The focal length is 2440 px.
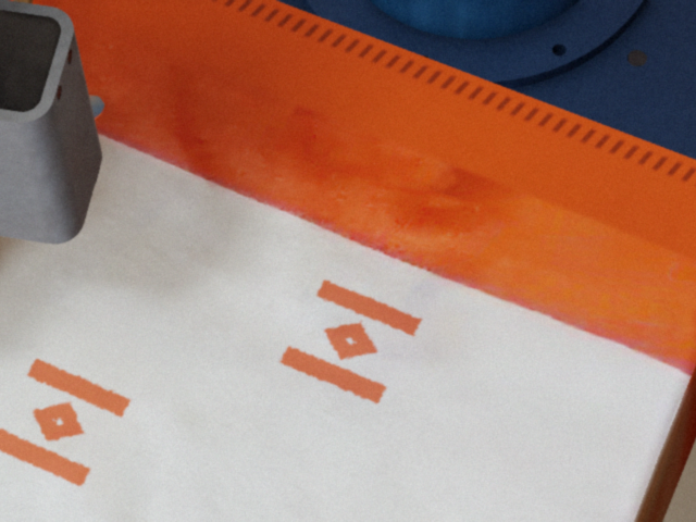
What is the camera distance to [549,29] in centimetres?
156.7

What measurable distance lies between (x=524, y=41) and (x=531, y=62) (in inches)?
0.64

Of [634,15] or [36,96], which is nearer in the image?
[36,96]

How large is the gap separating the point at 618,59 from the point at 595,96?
3.2 cm

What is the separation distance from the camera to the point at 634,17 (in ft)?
5.178

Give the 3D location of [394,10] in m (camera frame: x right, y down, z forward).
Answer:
(0.030, -0.161, 1.567)

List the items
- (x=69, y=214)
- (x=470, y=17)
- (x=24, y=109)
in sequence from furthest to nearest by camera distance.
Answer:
(x=470, y=17), (x=69, y=214), (x=24, y=109)

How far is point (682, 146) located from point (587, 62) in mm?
85

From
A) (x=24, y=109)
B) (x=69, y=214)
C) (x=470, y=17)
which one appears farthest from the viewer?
(x=470, y=17)

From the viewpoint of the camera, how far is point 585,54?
155.8cm

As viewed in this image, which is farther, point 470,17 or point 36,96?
point 470,17

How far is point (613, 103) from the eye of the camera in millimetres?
1550

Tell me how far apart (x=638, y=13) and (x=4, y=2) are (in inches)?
32.43

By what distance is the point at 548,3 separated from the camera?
155.3cm

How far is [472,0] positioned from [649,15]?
128 mm

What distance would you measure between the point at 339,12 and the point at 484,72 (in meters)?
0.104

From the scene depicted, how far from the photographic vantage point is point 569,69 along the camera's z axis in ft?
5.121

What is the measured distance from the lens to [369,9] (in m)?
1.578

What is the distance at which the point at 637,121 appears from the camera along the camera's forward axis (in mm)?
1543

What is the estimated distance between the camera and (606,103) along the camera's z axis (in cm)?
155.0

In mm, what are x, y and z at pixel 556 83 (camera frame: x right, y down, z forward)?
(133, -114, 1559)

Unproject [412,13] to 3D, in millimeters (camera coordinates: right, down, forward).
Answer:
(41, -158, 1558)

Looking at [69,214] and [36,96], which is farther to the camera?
[69,214]
